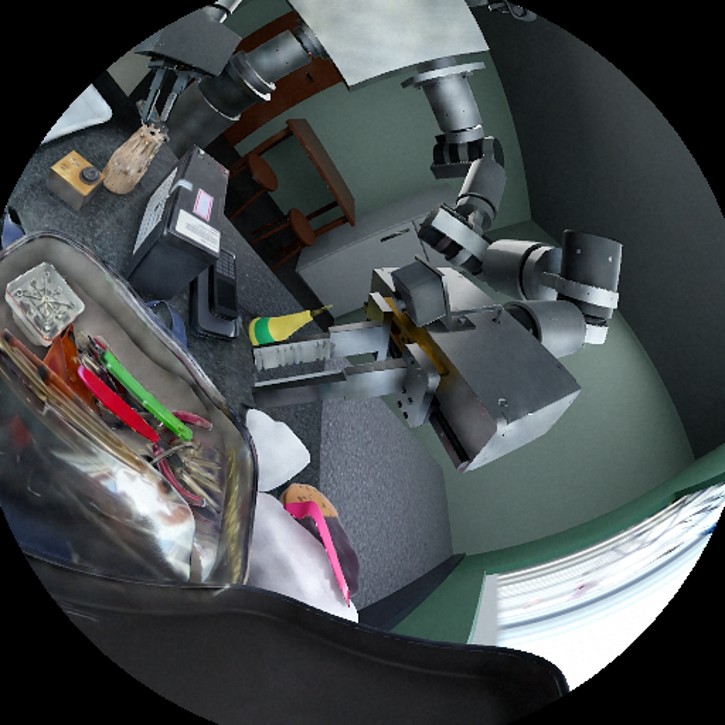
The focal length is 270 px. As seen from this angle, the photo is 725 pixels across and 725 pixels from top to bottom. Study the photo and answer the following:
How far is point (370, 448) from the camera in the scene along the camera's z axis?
0.655 metres

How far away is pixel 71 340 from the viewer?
106 mm

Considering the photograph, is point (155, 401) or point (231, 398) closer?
point (155, 401)

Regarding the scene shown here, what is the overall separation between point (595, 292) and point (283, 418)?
0.421 metres

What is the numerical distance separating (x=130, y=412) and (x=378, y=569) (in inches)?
23.00

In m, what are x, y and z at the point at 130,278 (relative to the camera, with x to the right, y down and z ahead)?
(-0.229, -0.083, 0.187)

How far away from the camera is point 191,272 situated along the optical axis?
8.66 inches

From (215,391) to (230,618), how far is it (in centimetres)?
18.2

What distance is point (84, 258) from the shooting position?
10.2cm

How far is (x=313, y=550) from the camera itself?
22.8 cm

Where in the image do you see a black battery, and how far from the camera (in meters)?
[184,232], 0.176 meters

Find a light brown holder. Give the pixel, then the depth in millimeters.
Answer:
[122,179], 162 millimeters

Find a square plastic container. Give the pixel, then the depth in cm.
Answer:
[65,298], 10.7 cm

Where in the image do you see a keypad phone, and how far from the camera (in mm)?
[228, 296], 305 mm

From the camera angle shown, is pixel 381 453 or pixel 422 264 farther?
pixel 381 453

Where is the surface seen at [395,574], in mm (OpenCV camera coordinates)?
(86, 550, 543)

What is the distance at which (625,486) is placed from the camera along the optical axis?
938 mm

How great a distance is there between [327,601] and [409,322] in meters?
0.267

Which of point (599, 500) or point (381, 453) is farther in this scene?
point (599, 500)

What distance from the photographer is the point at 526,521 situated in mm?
1180

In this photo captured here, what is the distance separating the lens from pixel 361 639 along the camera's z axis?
10.4 cm
